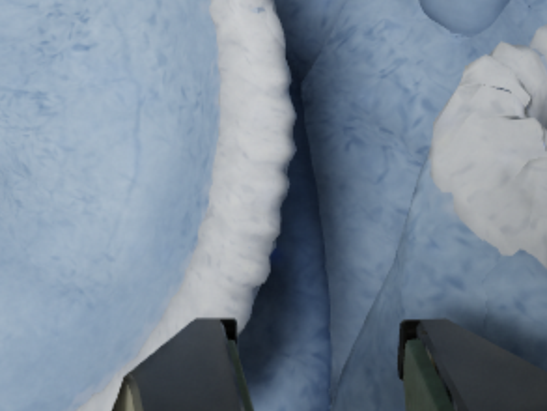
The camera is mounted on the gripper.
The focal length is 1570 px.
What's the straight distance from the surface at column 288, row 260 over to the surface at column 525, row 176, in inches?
2 inches

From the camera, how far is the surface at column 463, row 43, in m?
0.18 meters

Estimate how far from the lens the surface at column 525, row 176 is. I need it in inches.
5 inches

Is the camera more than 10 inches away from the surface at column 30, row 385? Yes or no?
no

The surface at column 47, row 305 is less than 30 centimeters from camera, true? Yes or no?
yes

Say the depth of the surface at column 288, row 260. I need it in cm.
19 centimeters

